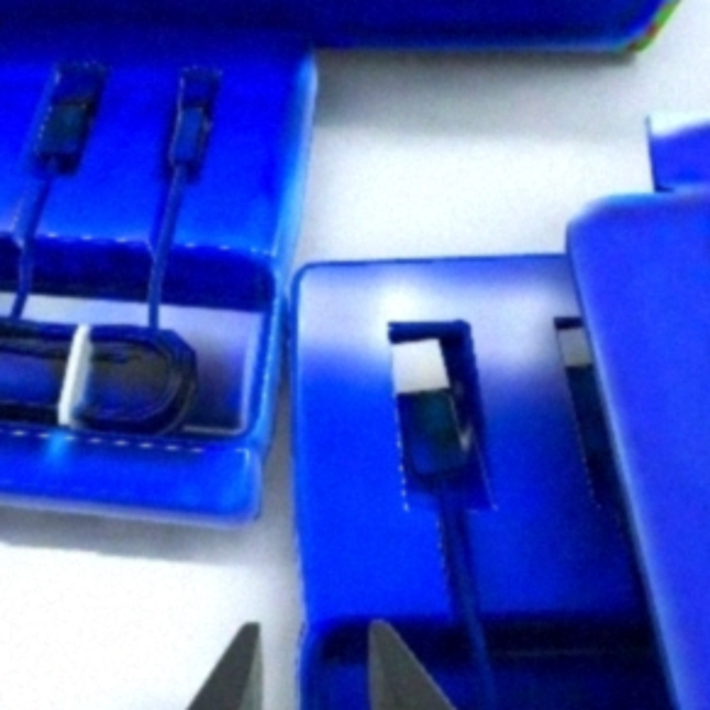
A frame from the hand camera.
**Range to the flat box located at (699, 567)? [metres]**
0.090 metres

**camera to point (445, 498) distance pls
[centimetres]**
11.8 centimetres

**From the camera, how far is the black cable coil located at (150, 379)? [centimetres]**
12.8 centimetres

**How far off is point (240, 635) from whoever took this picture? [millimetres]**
91 millimetres

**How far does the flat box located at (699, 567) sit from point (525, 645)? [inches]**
1.8 inches

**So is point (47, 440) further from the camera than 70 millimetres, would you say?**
yes

